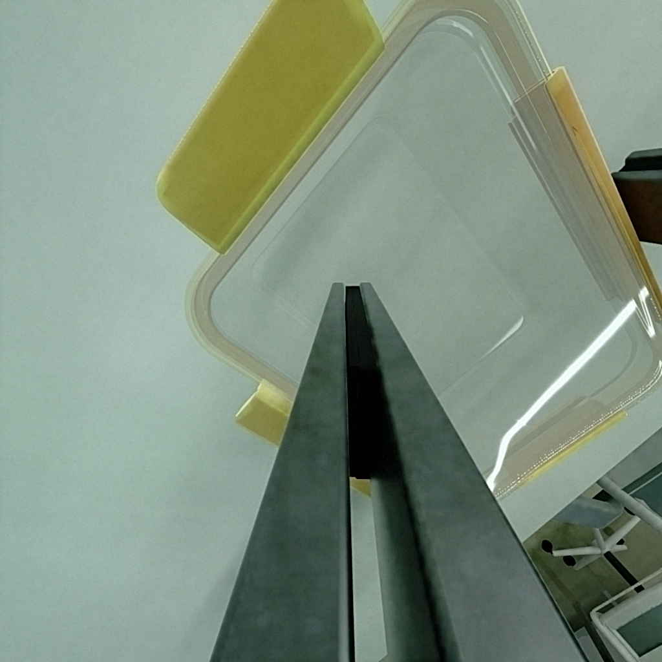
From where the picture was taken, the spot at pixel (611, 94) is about 14 cm away.
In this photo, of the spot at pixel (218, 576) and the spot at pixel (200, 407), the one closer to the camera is the spot at pixel (200, 407).
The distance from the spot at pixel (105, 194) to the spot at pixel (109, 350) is 9 cm.
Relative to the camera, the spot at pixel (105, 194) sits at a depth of 14 cm.
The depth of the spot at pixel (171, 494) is 22 cm.
